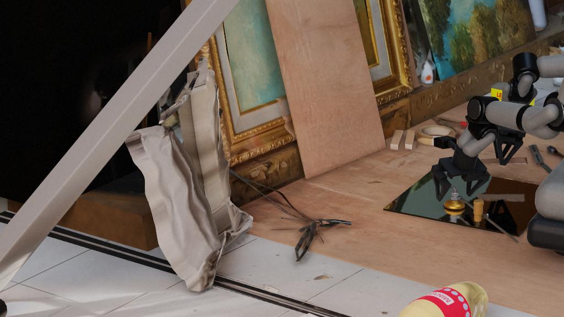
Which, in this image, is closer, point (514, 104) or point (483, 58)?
point (514, 104)

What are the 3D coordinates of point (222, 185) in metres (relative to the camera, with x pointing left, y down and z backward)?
(0.133, 0.061, -4.209)

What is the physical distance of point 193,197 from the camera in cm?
404.1

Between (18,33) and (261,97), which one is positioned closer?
(18,33)

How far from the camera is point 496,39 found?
5.485 meters

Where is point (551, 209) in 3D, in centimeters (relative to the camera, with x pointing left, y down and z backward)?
(-59.2, 11.2, -413.1)

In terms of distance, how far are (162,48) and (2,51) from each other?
50.2 centimetres

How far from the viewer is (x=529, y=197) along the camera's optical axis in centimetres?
458.9

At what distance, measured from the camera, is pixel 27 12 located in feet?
13.530

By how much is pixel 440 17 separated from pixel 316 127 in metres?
0.735

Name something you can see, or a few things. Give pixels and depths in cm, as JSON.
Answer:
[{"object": "grey knife", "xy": [537, 159], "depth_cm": 483.6}, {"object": "leaning plywood panel", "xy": [325, 83], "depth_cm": 476.3}, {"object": "crumpled beige wrapping", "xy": [185, 192], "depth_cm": 402.3}, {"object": "black plastic strap", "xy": [302, 229], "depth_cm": 431.4}]

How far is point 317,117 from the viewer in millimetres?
4725

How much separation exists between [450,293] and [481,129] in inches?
26.84

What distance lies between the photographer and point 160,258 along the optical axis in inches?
164.77

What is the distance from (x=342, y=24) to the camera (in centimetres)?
484.4

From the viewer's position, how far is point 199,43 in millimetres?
3872

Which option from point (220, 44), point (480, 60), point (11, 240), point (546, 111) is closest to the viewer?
point (11, 240)

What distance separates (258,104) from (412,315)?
42.15 inches
